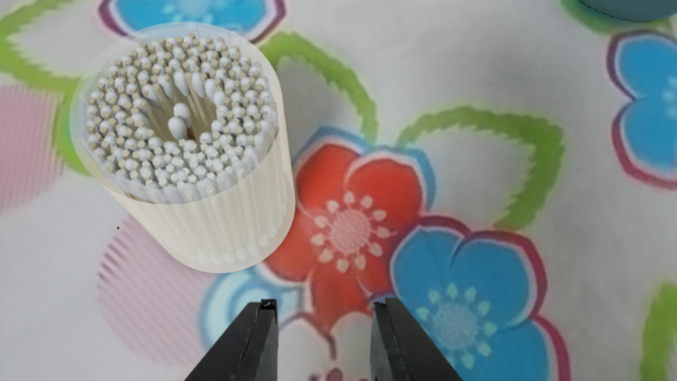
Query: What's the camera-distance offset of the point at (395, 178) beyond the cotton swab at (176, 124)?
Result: My estimate is 7.2 cm.
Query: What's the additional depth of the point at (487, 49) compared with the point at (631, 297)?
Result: Close to 4.3 cm.
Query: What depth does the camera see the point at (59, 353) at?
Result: Roughly 17.5 cm from the viewpoint.
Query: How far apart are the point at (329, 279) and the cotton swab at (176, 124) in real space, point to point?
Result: My estimate is 8.3 cm.
